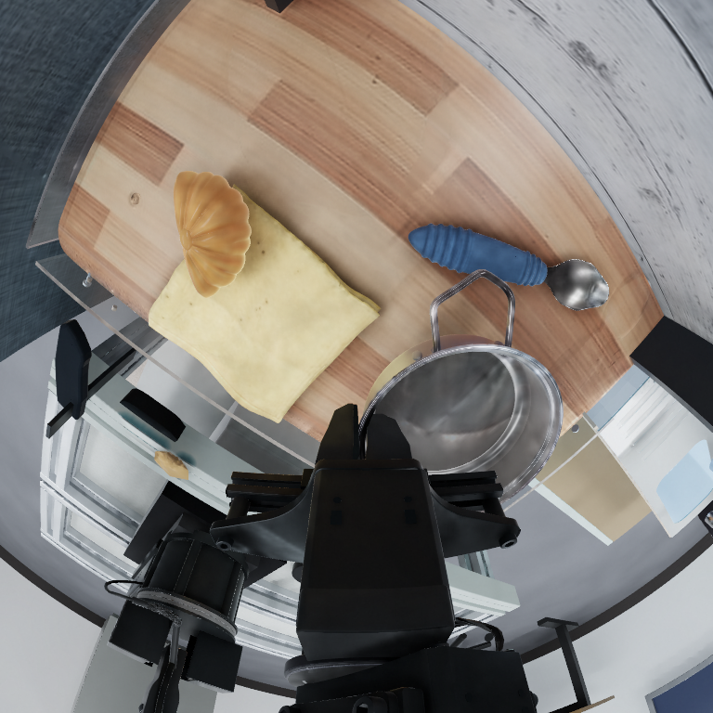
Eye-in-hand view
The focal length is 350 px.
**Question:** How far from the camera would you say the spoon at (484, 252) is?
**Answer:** I'd say 6.6 in.

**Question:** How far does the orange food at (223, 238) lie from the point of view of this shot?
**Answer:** The depth is 5.3 in.

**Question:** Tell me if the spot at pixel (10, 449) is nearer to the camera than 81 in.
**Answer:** Yes

